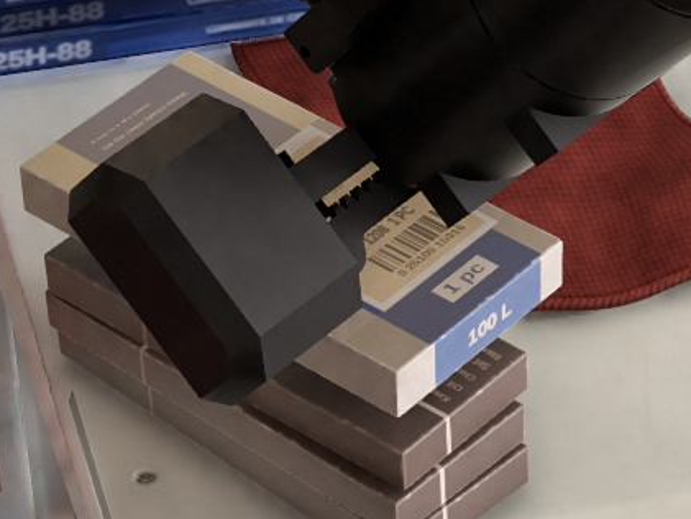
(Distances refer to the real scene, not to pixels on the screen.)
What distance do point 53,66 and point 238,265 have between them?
0.314 metres

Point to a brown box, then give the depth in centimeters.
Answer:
(361,490), 92.9 centimeters

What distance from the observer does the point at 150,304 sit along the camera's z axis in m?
0.833

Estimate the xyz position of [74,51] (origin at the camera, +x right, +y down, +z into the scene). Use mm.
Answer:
(-83, -63, 1123)

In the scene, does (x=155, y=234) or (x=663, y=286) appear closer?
(x=155, y=234)

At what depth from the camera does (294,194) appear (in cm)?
83.7

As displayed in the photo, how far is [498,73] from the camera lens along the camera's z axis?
0.813m

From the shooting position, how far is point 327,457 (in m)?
0.936

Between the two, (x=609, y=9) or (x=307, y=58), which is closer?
(x=609, y=9)

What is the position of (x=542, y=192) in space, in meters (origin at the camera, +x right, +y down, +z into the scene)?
(0.057, -0.019, 1.055)

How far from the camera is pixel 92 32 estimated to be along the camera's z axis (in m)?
1.120

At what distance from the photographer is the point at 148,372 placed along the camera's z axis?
0.974 metres

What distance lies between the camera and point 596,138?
1076 millimetres

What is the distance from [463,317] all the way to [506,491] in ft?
0.221

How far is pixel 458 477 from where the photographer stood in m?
0.938

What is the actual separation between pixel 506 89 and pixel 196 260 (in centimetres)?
7.9

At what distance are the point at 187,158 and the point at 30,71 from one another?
1.001ft

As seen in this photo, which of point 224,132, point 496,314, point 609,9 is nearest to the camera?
point 609,9
